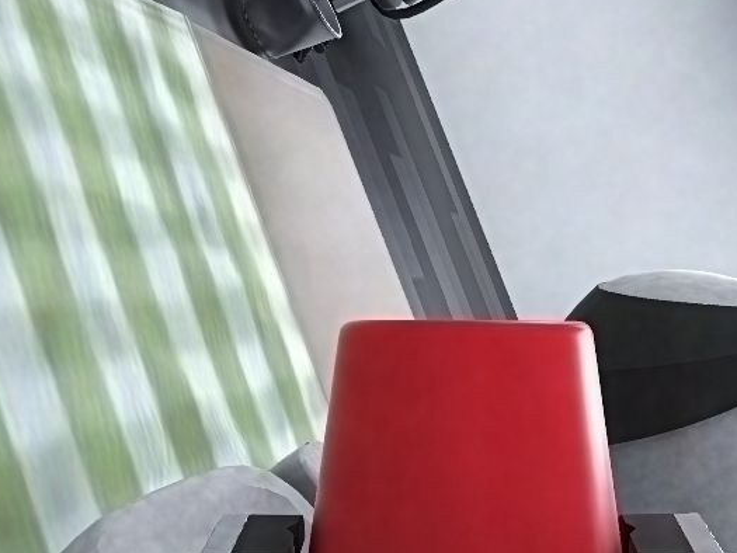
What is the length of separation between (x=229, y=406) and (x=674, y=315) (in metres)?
0.302

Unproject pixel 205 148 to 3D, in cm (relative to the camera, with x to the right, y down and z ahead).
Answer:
(-11.4, -9.1, 62.3)

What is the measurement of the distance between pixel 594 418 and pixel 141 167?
432 millimetres

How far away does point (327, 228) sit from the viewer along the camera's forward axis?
31.59 inches

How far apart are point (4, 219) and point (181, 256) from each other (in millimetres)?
141

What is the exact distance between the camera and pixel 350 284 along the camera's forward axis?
0.800 m

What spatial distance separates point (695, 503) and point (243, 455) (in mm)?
293

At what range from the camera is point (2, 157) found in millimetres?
418

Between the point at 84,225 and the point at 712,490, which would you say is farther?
the point at 84,225

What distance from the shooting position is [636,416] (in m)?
0.285

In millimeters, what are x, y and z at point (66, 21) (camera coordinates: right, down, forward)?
(-173, -147, 517)

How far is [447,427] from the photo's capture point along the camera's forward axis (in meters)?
0.136

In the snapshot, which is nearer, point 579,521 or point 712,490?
point 579,521

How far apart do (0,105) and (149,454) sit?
0.598ft

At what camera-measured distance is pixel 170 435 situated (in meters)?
0.452

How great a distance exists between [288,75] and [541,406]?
774mm

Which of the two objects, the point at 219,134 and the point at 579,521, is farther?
the point at 219,134

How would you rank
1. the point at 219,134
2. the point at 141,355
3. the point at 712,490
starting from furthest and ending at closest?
1. the point at 219,134
2. the point at 141,355
3. the point at 712,490

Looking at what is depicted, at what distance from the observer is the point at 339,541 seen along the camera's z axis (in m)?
0.143

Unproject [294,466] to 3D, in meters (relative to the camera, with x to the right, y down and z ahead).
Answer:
(-0.024, 0.062, 0.284)

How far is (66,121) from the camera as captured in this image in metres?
0.478

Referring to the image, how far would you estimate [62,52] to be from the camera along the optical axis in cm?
50.0

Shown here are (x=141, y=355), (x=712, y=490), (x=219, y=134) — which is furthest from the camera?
(x=219, y=134)
